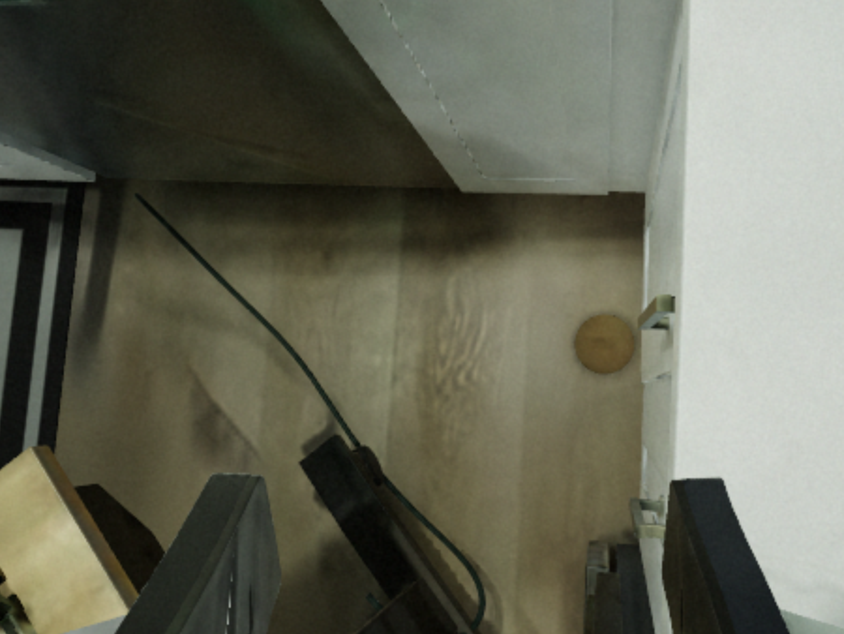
(1) Check whether the round brown disc measures more than 0.15 m from side to side.
Solution: No.
